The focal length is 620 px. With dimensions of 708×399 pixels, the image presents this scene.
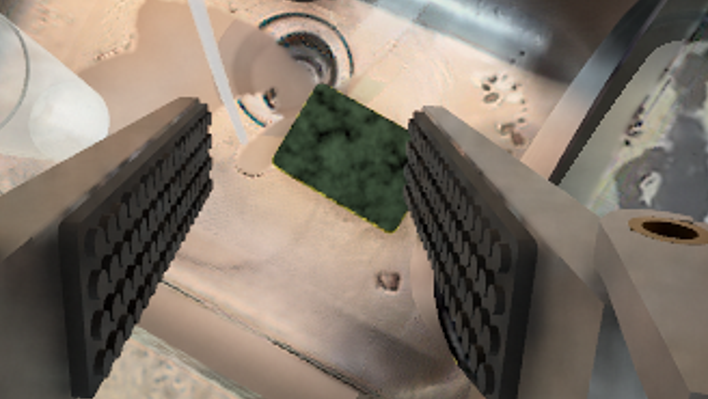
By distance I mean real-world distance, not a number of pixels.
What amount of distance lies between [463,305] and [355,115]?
36.9 cm

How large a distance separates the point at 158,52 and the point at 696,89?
1.205 feet

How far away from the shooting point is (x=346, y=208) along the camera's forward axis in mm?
443

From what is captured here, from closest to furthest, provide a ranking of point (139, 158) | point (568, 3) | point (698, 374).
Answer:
point (698, 374), point (139, 158), point (568, 3)

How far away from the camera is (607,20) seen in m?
0.383

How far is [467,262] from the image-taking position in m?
0.077

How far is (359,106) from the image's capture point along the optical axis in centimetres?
44.5

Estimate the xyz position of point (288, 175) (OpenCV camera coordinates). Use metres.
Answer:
(-0.049, -0.018, 0.456)

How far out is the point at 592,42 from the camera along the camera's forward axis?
1.351 feet

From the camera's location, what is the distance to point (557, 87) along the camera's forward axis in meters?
0.454

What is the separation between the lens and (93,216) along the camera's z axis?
64 mm

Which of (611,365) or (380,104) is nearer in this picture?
(611,365)

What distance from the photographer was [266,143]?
0.469 metres

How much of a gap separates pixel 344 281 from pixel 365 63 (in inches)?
6.51

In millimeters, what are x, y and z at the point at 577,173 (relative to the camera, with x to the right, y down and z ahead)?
(102, -12, 293)

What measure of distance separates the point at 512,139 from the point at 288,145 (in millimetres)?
164

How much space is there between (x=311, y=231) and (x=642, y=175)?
0.236 m

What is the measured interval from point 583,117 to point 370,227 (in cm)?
28.6

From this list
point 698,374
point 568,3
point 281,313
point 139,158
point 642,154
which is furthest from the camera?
point 281,313

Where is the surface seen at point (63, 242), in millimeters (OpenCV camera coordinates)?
(-29, 4, 59)

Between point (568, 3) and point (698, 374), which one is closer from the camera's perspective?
point (698, 374)

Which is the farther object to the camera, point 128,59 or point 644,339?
point 128,59

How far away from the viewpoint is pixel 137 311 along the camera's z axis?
7.8cm
